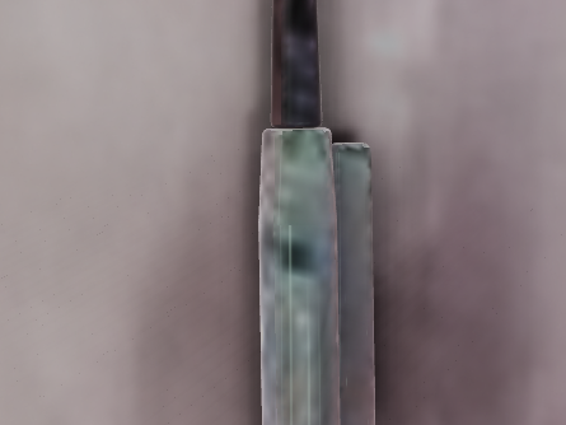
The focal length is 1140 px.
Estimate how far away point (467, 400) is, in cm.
15.3
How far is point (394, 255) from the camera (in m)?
0.152
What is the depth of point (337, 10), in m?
0.151
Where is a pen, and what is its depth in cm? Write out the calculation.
Position in the image: (335, 316)
Opposite edges: (259, 210), (372, 208)
Size in pixels = √((372 − 259)² + (210 − 208)²) = 113 px
True size ≈ 1.5 cm
Depth = focal length × true size ÷ size in pixels = 1140 × 1.5 ÷ 113 = 15.1 cm
